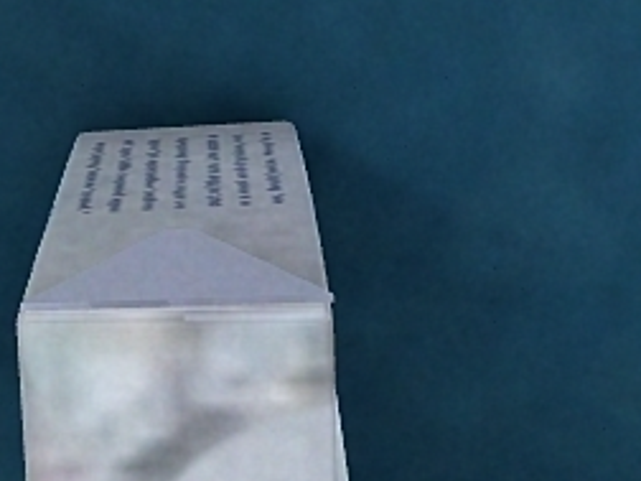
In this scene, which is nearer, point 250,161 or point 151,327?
point 151,327

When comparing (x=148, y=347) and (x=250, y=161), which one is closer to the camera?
(x=148, y=347)

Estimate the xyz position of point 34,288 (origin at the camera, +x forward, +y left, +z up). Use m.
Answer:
(0.171, 0.037, -0.006)

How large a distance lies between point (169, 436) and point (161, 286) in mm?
20

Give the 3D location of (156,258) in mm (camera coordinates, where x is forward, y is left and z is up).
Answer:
(175, 22, -2)

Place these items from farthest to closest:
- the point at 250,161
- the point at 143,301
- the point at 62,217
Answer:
the point at 250,161
the point at 62,217
the point at 143,301

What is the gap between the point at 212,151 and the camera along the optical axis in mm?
229

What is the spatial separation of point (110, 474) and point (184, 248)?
0.103ft

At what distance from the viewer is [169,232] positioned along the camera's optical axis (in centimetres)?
18.2

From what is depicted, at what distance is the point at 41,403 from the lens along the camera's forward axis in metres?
0.17

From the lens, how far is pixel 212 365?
6.57 inches

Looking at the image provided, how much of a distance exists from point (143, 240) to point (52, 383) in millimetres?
25

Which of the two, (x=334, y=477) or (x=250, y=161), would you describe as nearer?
(x=334, y=477)

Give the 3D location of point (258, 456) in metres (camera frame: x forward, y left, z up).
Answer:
(0.172, 0.008, -0.028)

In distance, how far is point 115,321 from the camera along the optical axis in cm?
16.4

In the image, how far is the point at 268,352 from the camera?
167mm

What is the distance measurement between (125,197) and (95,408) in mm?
47

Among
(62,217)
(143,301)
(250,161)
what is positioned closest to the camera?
(143,301)

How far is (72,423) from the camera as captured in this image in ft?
0.55

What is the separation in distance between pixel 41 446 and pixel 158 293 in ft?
0.08

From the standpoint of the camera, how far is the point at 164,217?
7.71 inches

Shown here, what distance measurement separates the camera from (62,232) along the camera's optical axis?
19.1 cm
